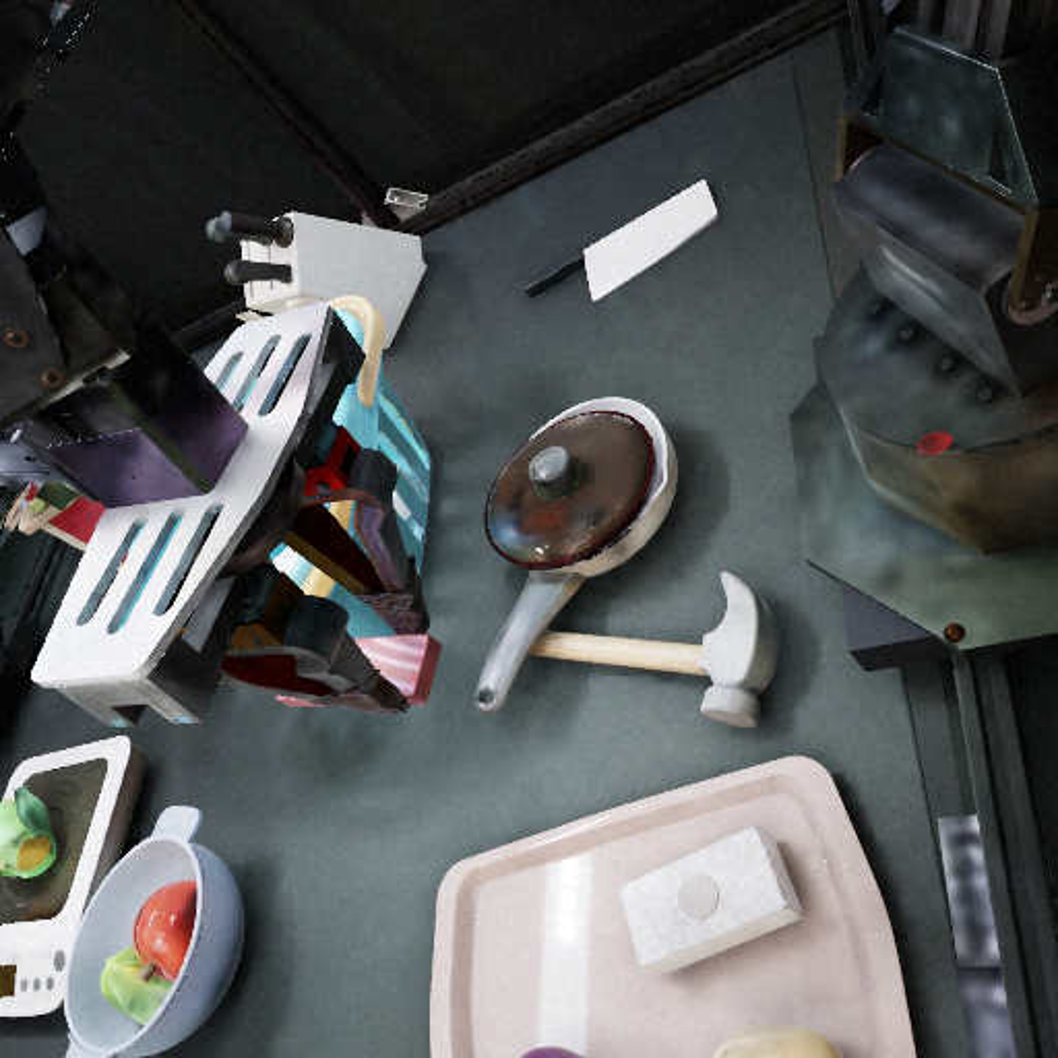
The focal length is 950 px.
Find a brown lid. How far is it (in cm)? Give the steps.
Location: (589, 474)
Edge pixels: (493, 548), (648, 432)
Size in the image = √((648 − 493)² + (548 − 432)²) = 194 px
Real size ≈ 11.2 cm
Distance = focal length × real size / size in the image = 950 × 11.2 / 194 = 54.8 cm
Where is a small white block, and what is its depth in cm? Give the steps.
Location: (742, 908)
Edge pixels: (630, 932), (785, 868)
Size in the image = √((785 − 630)² + (932 − 868)²) = 168 px
Real size ≈ 7.3 cm
Distance = focal length × real size / size in the image = 950 × 7.3 / 168 = 41.3 cm
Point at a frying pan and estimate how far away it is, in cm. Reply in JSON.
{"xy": [556, 583], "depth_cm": 54.0}
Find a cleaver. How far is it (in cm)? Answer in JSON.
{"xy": [674, 226], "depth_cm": 67.8}
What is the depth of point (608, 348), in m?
0.66
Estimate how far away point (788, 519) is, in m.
0.51
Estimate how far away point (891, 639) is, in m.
0.40
